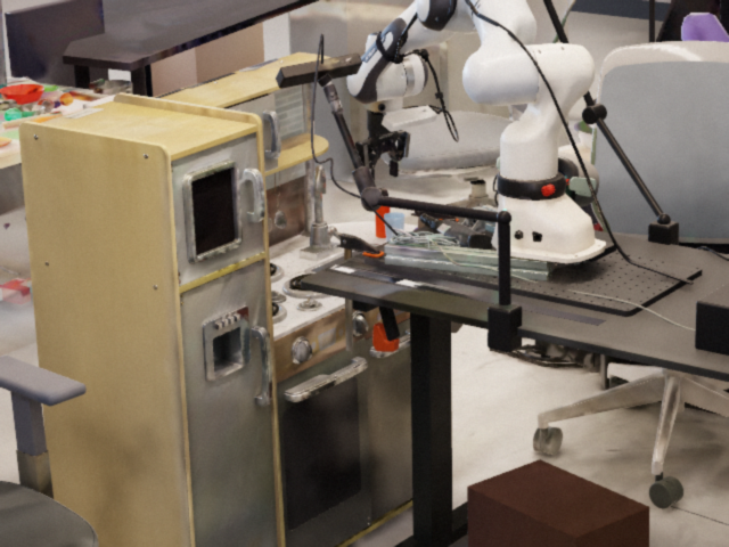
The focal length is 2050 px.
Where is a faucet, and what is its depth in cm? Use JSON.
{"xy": [318, 207], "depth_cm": 455.3}
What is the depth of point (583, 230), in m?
3.884
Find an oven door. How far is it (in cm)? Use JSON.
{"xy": [336, 498], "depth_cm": 436.5}
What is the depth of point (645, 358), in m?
3.535
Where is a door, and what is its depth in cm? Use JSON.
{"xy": [228, 210], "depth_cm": 391.6}
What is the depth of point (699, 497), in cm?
462.8
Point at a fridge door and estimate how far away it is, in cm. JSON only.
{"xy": [216, 427], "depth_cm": 400.1}
